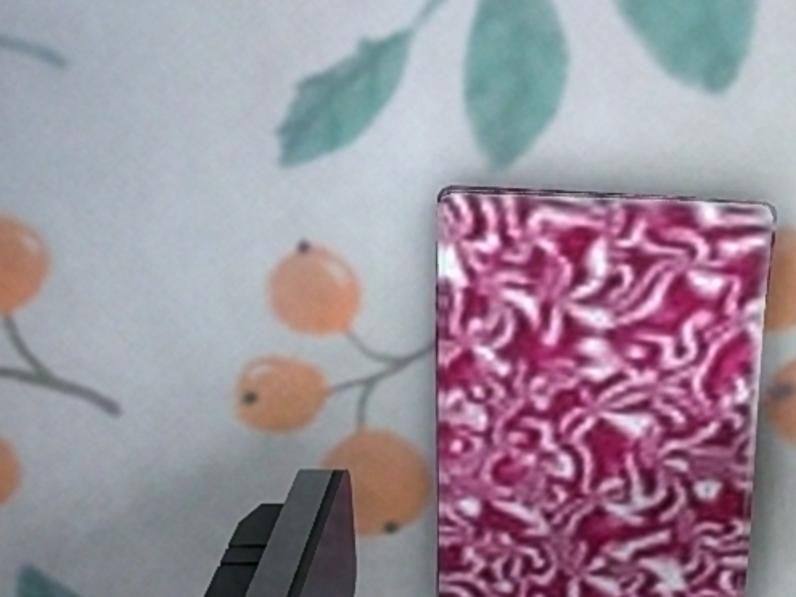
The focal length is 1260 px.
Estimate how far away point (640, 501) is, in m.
0.229
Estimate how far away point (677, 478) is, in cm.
22.8
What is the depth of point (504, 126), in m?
0.211
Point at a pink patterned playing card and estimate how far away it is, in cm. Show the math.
Pixel: (586, 483)
Endpoints: (439, 410), (757, 420)
Size in the image = sqrt((757 - 439)^2 + (420 - 410)^2) = 318 px
Actual size ≈ 5.6 cm
Distance = focal length * actual size / size in the image = 1260 * 5.6 / 318 = 22.2 cm
